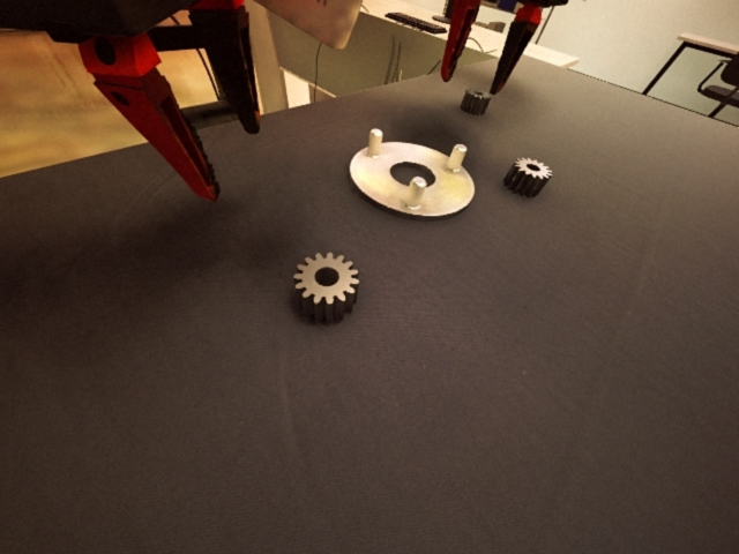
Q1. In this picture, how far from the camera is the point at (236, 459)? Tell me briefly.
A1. Roughly 13.0 centimetres.

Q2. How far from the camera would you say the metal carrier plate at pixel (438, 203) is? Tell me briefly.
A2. I'd say 26.4 centimetres.

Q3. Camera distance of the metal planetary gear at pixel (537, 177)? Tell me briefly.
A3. Somewhere near 29.0 centimetres.

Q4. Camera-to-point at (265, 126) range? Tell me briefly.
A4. I'd estimate 33.0 centimetres.

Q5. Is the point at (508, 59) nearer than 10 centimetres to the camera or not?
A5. nope

